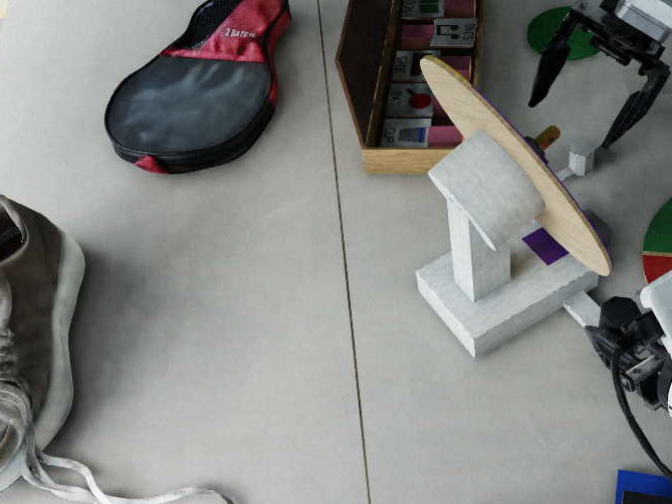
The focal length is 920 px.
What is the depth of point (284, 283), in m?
0.814
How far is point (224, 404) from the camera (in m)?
0.743
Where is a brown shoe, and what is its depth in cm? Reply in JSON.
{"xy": [50, 279], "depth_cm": 78.2}
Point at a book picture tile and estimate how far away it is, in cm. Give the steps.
Position in the image: (447, 9)
Edge pixels: (403, 6), (475, 6)
Span in pixels = 475 - 403 = 72 px
Real span ≈ 7.9 cm
Depth = focal length * real span / span in pixels = 920 * 7.9 / 72 = 100.9 cm
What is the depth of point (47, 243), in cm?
79.0
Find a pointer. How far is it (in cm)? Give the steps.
Position in the image: (583, 165)
Edge pixels: (573, 142), (590, 172)
Span in pixels = sqrt((590 - 573)^2 + (172 - 142)^2) = 34 px
Real span ≈ 3.3 cm
Depth = focal length * real span / span in pixels = 920 * 3.3 / 34 = 89.3 cm
